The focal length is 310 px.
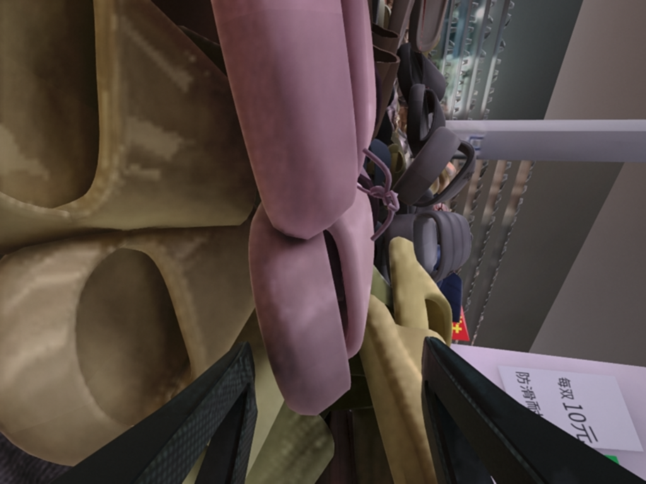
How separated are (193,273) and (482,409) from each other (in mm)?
116

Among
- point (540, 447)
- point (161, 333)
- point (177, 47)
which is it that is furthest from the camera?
point (161, 333)

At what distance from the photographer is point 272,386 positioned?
21.0 centimetres

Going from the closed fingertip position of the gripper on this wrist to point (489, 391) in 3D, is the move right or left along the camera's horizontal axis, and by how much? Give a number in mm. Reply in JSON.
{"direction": "right", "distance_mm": 31}

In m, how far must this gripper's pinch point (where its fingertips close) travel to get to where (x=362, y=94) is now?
0.091

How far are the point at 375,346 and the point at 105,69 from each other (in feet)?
0.716

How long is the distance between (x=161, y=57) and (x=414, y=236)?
1.421 feet

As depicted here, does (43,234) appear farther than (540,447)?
Yes

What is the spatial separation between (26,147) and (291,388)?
0.358 ft

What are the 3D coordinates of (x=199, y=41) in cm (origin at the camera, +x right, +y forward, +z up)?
(-6.1, 15.4, 9.9)

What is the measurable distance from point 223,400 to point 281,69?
74mm

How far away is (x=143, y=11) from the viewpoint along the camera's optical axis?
11.2 cm

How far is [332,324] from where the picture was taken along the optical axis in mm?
99

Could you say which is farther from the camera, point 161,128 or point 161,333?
point 161,333

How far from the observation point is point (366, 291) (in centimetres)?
16.1

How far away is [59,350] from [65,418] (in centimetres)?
2.1

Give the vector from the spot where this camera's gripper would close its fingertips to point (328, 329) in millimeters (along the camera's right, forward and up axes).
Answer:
(-2, 1, 8)

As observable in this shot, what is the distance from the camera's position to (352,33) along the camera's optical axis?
0.340ft

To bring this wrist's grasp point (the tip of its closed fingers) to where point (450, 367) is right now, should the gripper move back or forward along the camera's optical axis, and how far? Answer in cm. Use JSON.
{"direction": "back", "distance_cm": 2.1}

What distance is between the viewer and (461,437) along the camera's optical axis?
0.261 feet

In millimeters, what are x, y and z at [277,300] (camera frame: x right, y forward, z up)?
(-13, 92, -17)

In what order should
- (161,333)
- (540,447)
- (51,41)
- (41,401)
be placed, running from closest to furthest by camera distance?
(540,447), (41,401), (51,41), (161,333)

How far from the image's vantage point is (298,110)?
0.213ft

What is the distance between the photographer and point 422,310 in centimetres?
27.5

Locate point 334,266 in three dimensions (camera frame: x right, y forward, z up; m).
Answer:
(0.006, 0.167, -0.013)

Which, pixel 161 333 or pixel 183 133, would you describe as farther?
pixel 161 333

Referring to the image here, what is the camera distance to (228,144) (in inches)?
5.80
